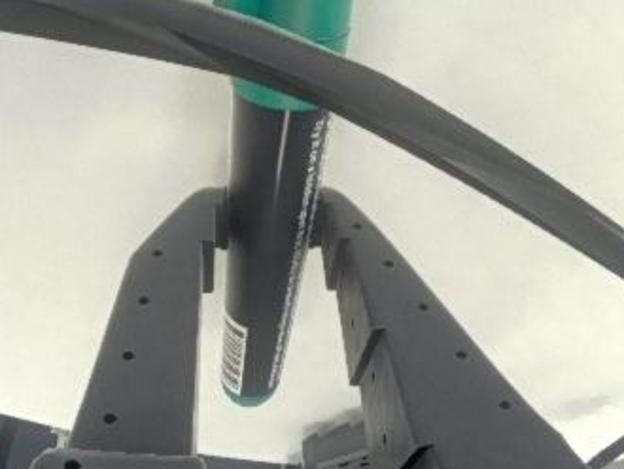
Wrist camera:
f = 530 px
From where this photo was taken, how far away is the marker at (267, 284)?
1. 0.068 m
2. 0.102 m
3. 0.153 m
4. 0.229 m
2. 0.102 m
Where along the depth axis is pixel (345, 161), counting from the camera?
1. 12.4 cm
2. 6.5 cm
1. 12.4 cm
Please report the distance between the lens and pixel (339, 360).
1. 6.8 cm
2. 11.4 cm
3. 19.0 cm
3. 19.0 cm
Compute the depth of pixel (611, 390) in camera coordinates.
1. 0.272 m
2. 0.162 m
1. 0.272 m
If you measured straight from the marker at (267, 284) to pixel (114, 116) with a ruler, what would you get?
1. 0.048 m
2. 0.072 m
1. 0.048 m
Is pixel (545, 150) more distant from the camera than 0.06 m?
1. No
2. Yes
2. Yes
